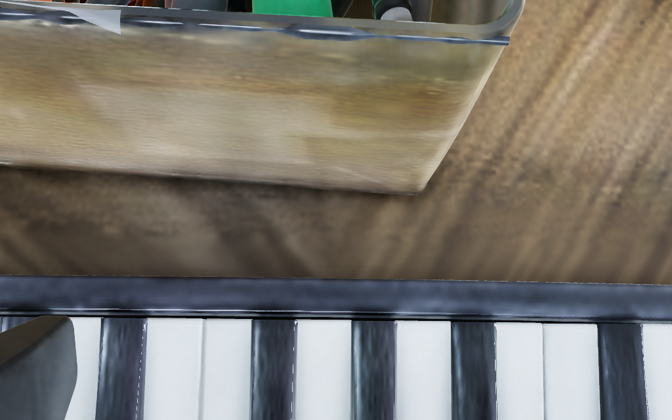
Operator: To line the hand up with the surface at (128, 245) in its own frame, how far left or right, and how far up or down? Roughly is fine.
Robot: Aligning the claw with the surface at (128, 245) in the gripper's frame takes 2 inches to the left and 1 inch down.
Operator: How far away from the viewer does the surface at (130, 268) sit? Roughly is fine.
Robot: 8 inches from the camera.
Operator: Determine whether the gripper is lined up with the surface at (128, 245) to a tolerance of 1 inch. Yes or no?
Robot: No
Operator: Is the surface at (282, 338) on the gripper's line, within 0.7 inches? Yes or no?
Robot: No
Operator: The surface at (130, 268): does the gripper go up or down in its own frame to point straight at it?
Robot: For pointing at the surface at (130, 268), the required vertical shift in gripper coordinates is down.
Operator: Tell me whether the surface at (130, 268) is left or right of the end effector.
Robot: Hmm, left.
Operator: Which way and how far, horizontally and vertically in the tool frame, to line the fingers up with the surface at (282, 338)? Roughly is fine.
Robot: Shift 1 inch to the left and 1 inch down.
